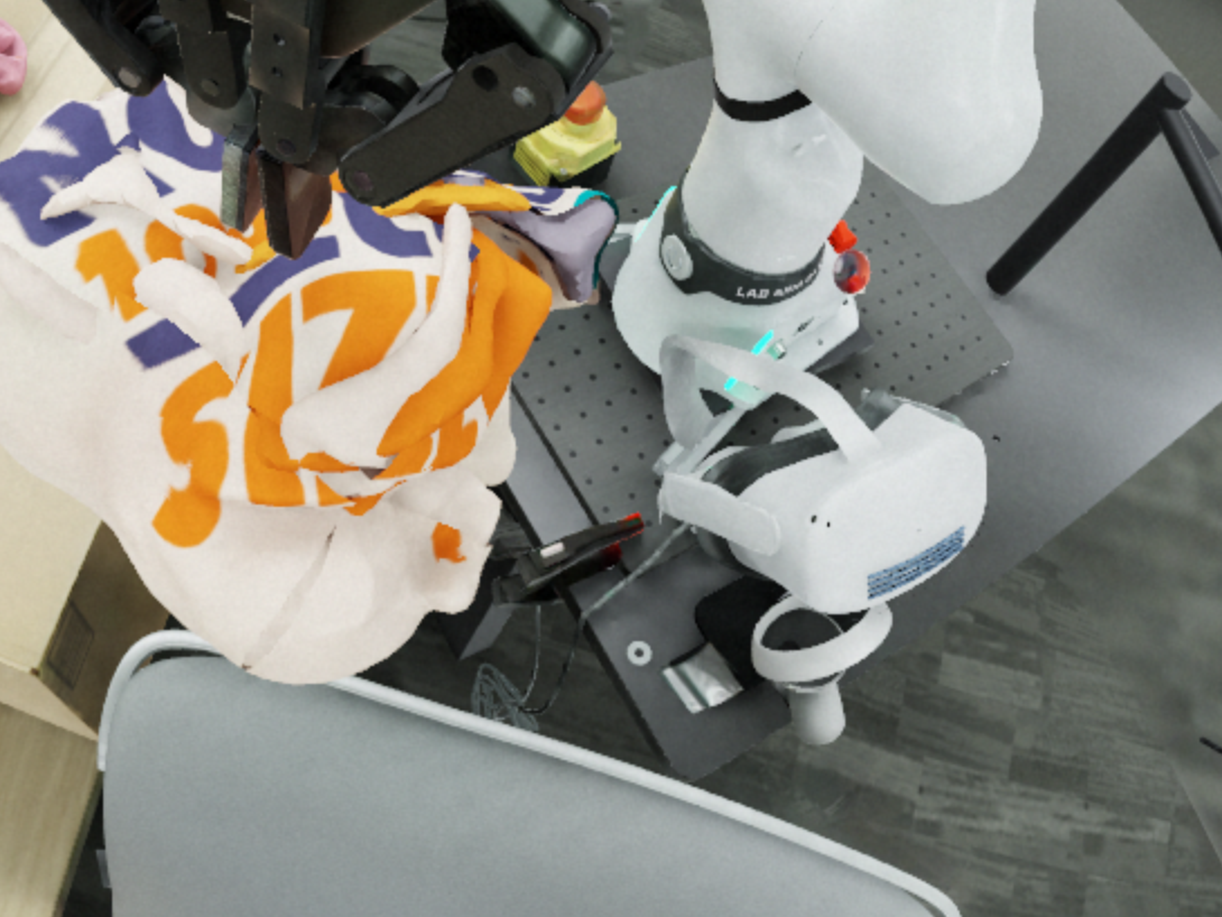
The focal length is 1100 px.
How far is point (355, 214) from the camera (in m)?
0.288
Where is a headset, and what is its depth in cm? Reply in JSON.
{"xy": [832, 516], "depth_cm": 61.7}
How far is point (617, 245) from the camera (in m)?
0.913
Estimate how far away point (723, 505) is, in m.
0.680
